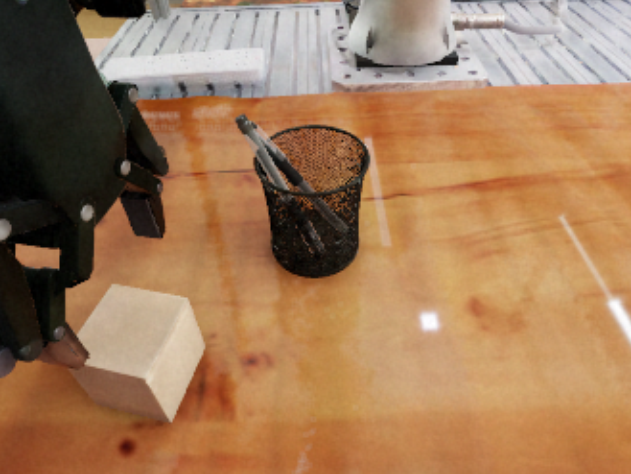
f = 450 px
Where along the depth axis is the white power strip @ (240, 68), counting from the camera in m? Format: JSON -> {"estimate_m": 0.618}
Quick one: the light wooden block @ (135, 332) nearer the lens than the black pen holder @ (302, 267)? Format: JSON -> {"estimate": true}
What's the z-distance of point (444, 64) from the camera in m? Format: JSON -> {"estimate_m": 0.632}
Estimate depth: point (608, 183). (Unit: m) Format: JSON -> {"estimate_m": 0.472}
